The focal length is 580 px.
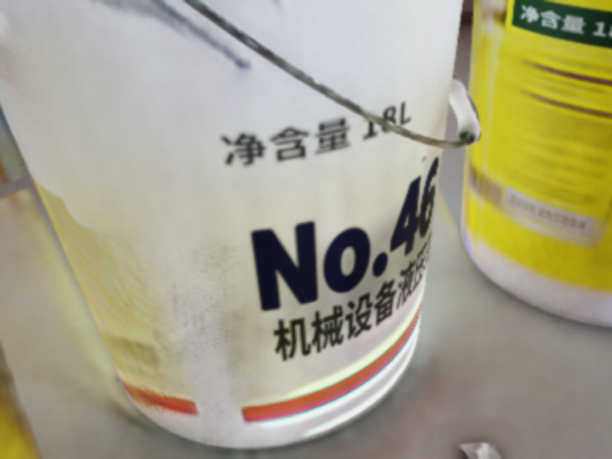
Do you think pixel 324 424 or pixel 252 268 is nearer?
pixel 252 268

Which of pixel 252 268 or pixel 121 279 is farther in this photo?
pixel 121 279

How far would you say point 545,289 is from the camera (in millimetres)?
486

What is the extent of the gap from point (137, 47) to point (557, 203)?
33.3 cm

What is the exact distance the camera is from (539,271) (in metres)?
0.480

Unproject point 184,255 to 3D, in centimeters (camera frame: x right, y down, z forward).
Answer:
(-6.2, 1.3, 29.8)

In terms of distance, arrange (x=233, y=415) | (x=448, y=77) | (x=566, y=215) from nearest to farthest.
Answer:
(x=448, y=77), (x=233, y=415), (x=566, y=215)

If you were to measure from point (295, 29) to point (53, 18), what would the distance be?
0.315 feet

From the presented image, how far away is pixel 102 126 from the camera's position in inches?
10.26

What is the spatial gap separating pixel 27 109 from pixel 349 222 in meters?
0.164

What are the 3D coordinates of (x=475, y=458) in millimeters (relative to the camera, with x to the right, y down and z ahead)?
(112, 152, 376)

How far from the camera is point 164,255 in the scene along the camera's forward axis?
0.301 metres

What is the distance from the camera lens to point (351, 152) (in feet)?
0.916

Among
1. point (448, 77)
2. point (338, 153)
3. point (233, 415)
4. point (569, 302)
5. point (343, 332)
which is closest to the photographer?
point (338, 153)

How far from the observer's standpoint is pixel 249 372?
0.351 metres

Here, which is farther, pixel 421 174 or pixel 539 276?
pixel 539 276

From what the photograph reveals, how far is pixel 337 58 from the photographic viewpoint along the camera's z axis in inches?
9.76

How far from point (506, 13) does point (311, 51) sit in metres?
0.229

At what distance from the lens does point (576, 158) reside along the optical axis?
405mm

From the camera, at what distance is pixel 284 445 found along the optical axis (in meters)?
0.401

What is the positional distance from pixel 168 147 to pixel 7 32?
8.1 centimetres

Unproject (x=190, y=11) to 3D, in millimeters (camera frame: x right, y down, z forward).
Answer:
(-44, -83, 223)

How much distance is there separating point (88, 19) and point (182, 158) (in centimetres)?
6.6
